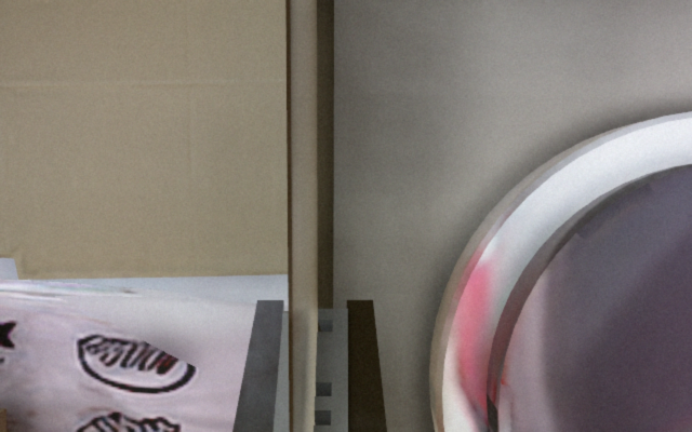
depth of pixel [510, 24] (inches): 5.2
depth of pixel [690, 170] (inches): 4.3
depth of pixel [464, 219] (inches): 5.4
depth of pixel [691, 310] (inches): 4.3
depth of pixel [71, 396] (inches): 11.4
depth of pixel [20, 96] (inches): 10.7
